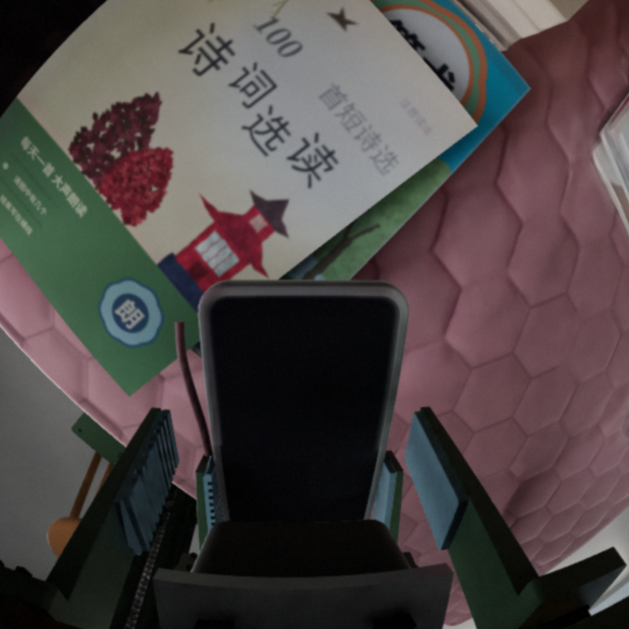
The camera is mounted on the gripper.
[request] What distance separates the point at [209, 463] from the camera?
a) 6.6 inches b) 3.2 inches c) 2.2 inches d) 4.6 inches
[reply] a
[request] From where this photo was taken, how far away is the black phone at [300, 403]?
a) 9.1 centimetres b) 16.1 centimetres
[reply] b
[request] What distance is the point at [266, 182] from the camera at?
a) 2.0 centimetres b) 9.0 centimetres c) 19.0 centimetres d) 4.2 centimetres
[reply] c
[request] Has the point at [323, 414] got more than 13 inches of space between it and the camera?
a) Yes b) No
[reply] b
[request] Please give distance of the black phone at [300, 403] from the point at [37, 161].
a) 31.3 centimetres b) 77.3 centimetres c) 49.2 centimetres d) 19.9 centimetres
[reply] d
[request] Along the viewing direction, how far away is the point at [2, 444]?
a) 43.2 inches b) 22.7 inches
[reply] a
